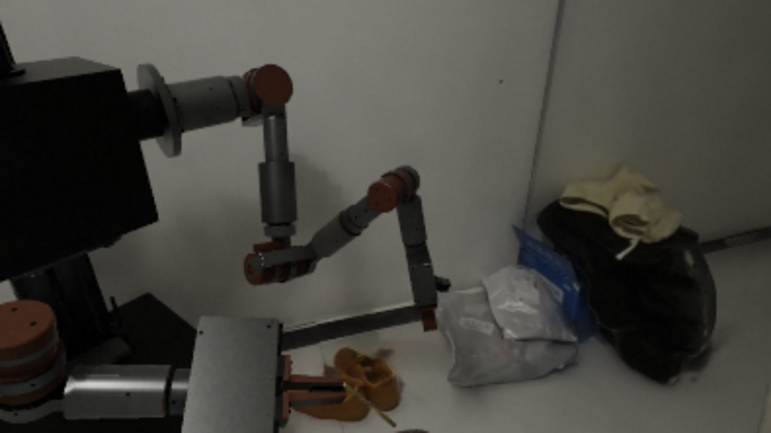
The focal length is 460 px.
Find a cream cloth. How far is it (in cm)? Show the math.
Pixel: (658, 215)
Opposite edges: (588, 181), (679, 225)
Size in the image = sqrt((679 - 588)^2 + (225 - 181)^2) = 101 px
Actual size ≈ 32.6 cm
Distance from the camera = focal length * actual size / size in the image = 460 * 32.6 / 101 = 148.5 cm
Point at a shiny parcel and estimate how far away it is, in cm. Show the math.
Pixel: (535, 299)
Opposite edges: (501, 267), (541, 339)
Size in the image = sqrt((541 - 501)^2 + (339 - 267)^2) = 82 px
Actual size ≈ 28.6 cm
Distance from the camera = focal length * actual size / size in the image = 460 * 28.6 / 82 = 160.4 cm
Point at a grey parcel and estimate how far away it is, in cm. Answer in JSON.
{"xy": [483, 350], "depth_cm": 146.4}
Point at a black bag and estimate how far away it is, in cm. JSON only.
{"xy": [650, 320], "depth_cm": 142.0}
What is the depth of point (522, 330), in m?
1.502
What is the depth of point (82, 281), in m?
1.062
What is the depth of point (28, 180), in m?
0.687
